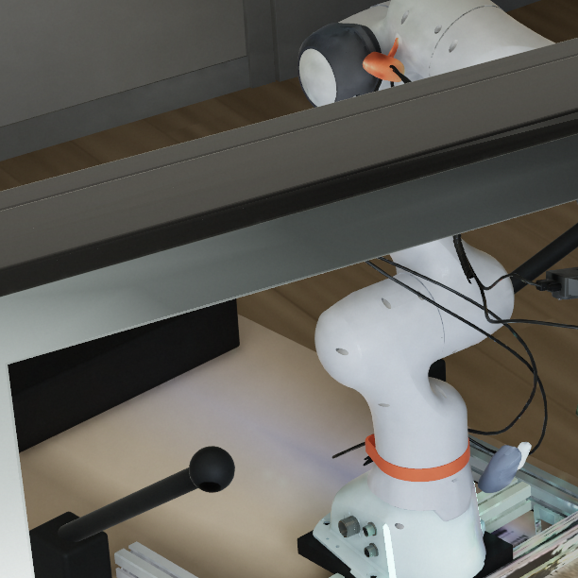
(1) Please estimate how far the point at (382, 6) lies from the point at (306, 482). Measure in metres. Number only.
Solution: 0.81
(2) The point at (306, 482) closer than 1 metre to the lens?
Solution: no
(3) Tell me the distance from the camera to the point at (454, 16). Measure in metres. Number only.
Solution: 2.95
(4) I want to know how far the point at (446, 414) is from the camera. Measure in metres. Number only.
Solution: 3.26
